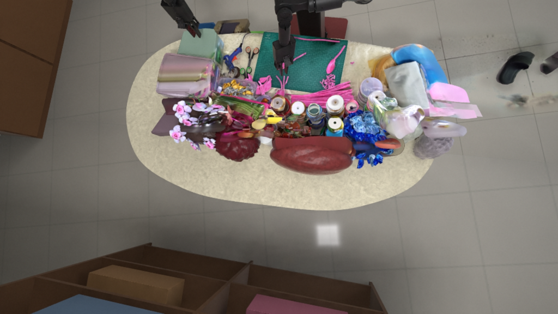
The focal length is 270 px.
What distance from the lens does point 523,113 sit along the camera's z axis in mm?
1836

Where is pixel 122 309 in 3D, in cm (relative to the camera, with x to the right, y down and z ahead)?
(-67.8, 66.1, 116.1)

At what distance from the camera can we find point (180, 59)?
4.362ft

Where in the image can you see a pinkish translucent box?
(188,68)

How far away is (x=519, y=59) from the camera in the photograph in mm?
1831

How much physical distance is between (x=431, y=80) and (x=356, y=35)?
1.14 meters

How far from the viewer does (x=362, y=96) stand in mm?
1211

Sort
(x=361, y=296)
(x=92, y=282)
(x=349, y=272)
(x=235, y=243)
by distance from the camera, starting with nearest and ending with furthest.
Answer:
(x=92, y=282), (x=361, y=296), (x=349, y=272), (x=235, y=243)

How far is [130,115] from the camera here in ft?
4.98

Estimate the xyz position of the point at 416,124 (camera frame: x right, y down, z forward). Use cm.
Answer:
(50.9, -12.2, 98.9)

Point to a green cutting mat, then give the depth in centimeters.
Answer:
[317, 59], 136.8 centimeters

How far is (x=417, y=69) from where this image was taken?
3.794ft

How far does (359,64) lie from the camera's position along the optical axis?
4.365 feet

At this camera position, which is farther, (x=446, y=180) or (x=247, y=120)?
(x=446, y=180)

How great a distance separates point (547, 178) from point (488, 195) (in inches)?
14.84

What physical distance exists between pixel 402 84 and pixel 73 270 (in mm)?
1966

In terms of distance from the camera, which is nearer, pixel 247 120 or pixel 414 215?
pixel 247 120

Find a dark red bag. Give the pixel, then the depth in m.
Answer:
(286,155), 1.083 m

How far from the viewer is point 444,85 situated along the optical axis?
1.14 m

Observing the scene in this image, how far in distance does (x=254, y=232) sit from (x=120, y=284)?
905 millimetres
